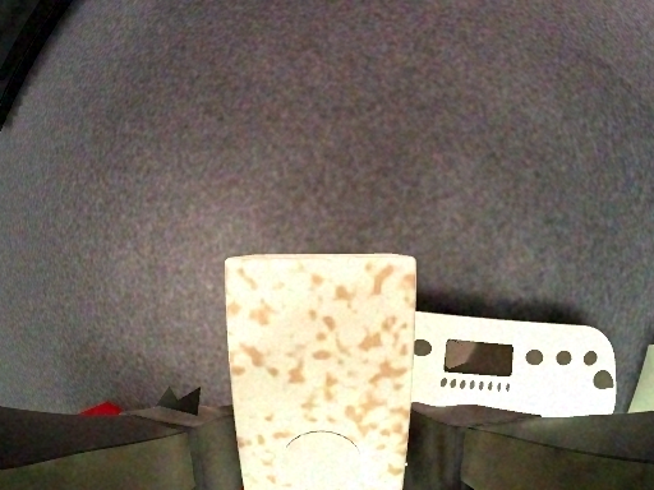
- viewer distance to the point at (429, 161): 14 centimetres
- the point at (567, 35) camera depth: 12 centimetres
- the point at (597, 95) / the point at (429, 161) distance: 10 centimetres
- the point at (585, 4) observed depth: 12 centimetres
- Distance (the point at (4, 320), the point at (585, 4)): 48 centimetres
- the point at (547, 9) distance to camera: 12 centimetres
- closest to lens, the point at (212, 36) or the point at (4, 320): The point at (212, 36)
